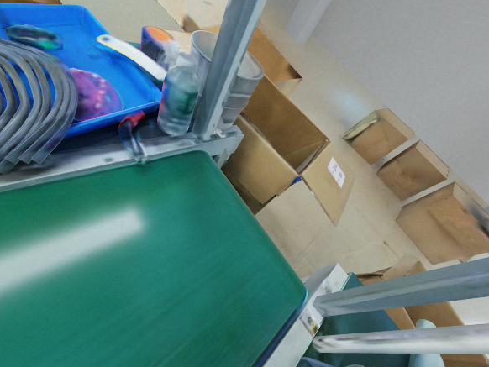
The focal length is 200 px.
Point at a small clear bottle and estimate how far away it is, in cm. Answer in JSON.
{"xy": [177, 112], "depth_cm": 40.0}
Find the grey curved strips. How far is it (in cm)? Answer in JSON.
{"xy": [60, 121], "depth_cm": 30.2}
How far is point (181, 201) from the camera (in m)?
0.39
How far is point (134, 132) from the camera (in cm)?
41.3
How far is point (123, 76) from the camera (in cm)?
47.9
